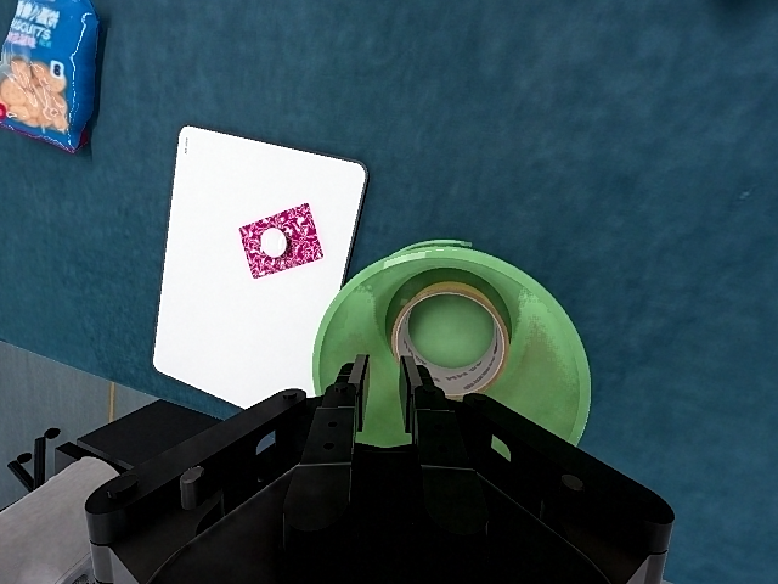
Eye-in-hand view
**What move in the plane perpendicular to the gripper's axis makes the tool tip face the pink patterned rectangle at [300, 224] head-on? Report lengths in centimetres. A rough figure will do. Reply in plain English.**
That's 8 cm left and 9 cm up.

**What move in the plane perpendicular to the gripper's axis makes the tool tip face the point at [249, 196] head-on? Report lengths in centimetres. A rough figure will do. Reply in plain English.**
That's 14 cm left and 12 cm up.

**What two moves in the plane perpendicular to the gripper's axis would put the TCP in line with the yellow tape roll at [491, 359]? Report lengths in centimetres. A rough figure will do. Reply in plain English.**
Move 9 cm right and 2 cm down.

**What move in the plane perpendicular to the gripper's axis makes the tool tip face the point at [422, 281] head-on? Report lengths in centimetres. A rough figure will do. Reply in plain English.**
That's 3 cm right and 4 cm up.

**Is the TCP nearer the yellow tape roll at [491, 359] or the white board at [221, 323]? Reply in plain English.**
I'd say the yellow tape roll.

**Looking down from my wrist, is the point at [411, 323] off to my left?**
No.

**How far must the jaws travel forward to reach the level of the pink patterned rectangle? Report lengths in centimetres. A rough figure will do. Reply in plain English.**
Still 14 cm.

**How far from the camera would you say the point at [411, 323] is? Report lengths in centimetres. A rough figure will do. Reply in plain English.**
It's 27 cm away.

